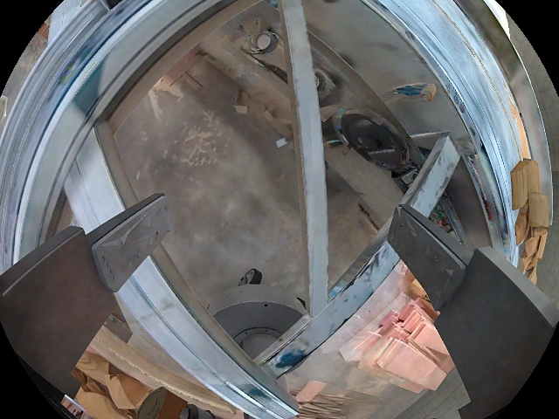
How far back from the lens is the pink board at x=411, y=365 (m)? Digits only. 1.077
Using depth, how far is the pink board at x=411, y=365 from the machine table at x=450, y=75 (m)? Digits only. 1.866
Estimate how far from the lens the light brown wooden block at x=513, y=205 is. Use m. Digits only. 0.284
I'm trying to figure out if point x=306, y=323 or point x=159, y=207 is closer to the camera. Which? point x=159, y=207
